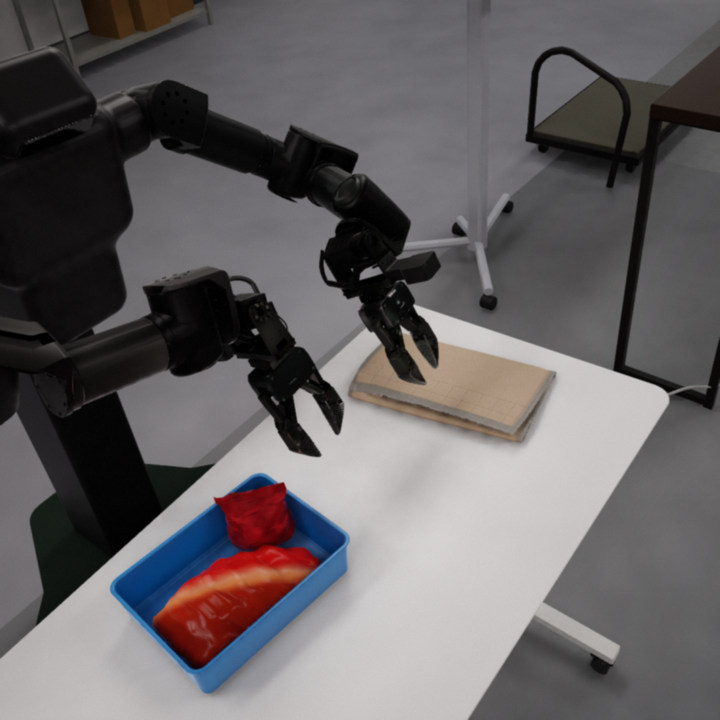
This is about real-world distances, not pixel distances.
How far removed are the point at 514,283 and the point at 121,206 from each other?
6.872 ft

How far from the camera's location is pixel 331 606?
46.83 inches

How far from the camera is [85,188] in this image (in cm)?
123.0

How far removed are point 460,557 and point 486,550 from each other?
4.1 centimetres

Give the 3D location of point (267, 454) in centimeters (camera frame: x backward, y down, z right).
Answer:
(-144.4, 16.6, -16.2)

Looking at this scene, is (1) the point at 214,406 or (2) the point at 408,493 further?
(1) the point at 214,406

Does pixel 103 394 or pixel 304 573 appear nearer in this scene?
pixel 103 394

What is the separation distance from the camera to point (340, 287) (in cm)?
132.1

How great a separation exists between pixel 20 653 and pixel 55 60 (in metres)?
0.831

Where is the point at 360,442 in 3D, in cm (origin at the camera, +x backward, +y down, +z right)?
(-144.3, 14.5, 0.1)

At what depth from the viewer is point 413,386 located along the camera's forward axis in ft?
4.907

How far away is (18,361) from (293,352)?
0.395 m

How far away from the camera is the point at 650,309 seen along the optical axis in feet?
9.725

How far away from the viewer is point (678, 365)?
2.717m

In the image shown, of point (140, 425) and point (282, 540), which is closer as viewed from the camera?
point (282, 540)

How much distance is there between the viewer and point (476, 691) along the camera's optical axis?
1067 mm

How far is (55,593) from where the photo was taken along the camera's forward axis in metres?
1.833
